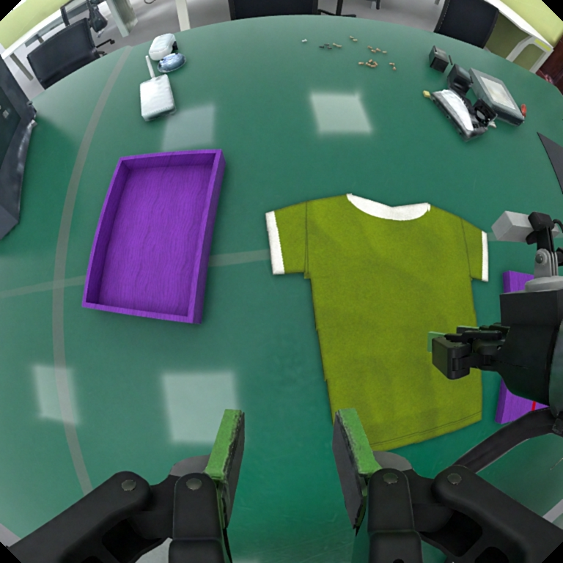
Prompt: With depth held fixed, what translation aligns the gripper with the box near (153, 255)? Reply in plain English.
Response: Relative to where the gripper currently aims, the box near (153, 255) lies 209 mm to the left and 71 mm up.

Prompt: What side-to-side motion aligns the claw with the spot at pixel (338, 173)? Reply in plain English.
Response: I need to move sideways to line up with the spot at pixel (338, 173), and the move is 94 mm to the right.

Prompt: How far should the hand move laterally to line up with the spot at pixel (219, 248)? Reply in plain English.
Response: Measured sideways from the fingers, the position of the spot at pixel (219, 248) is 98 mm to the left.

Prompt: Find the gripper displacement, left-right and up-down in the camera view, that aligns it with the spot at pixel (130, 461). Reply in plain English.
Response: For the TCP to aim directly at the spot at pixel (130, 461), the required in-plane correction is 264 mm to the left and 271 mm down.

